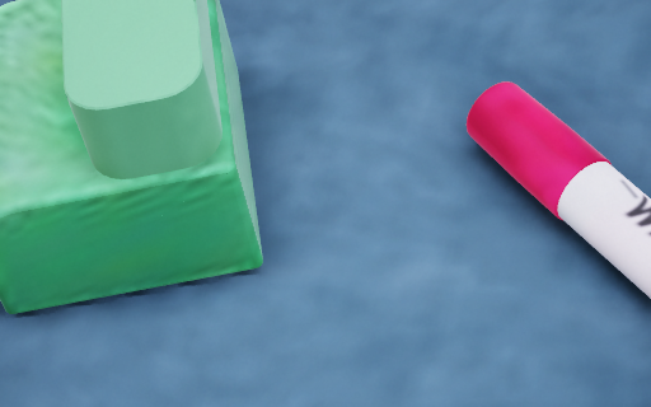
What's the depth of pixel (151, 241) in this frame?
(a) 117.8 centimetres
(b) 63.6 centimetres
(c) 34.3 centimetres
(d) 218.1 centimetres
c
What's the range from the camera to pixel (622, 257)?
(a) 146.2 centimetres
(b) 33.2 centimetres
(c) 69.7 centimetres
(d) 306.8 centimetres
b
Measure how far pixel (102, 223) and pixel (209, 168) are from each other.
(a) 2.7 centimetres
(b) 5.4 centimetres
a
